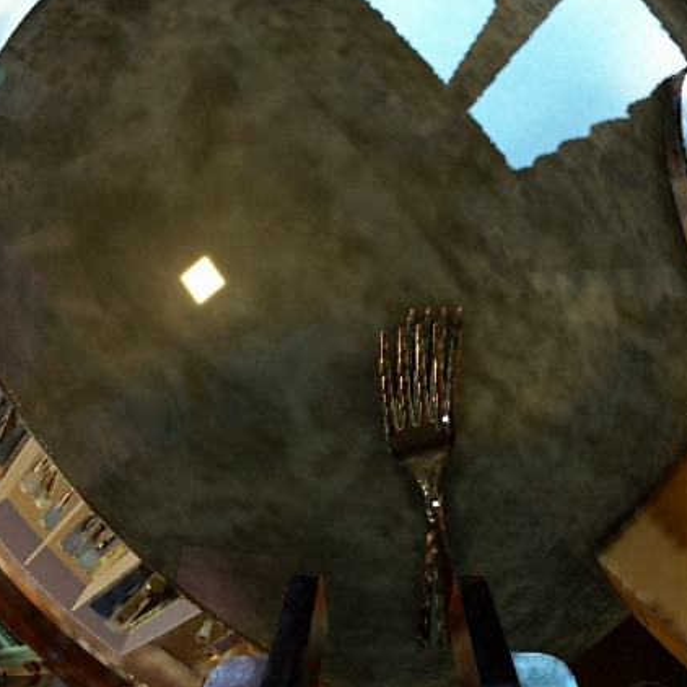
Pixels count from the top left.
Reaching the fork at <453, 350> means the fingers travel 0.9 in right, 2.0 in up and 2.5 in forward.
The in-plane displacement between the gripper axis and the cutlery tray at <64, 577> amounts to 13.9 in left and 9.1 in down.
The forward distance from the fingertips along the gripper's axis to the cutlery tray at <64, 577> is 5.6 in.
To line the gripper up with the spot at pixel <679, 88>, it should move 6.6 in right and 7.6 in up.
Looking down the gripper's axis, the fingertips are behind the spot at pixel <679, 88> by 3.8 in.
Measured against the claw, the spot at pixel <661, 546> lies right.
